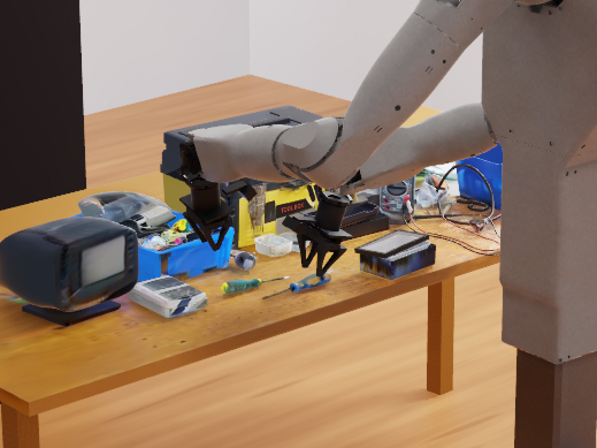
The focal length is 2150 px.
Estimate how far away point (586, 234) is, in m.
4.010
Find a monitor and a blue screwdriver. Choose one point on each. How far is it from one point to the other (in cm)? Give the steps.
Monitor: at (100, 251), depth ≈ 421.3 cm
Blue screwdriver: at (296, 286), depth ≈ 440.3 cm
Gap in the image plane ≈ 38.6 cm
Depth gap = 440.3 − 421.3 = 19.0 cm
Total distance = √(gap in the image plane² + depth gap²) = √(38.6² + 19.0²) = 43.0 cm
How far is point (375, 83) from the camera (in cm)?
374.2
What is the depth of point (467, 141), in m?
4.273
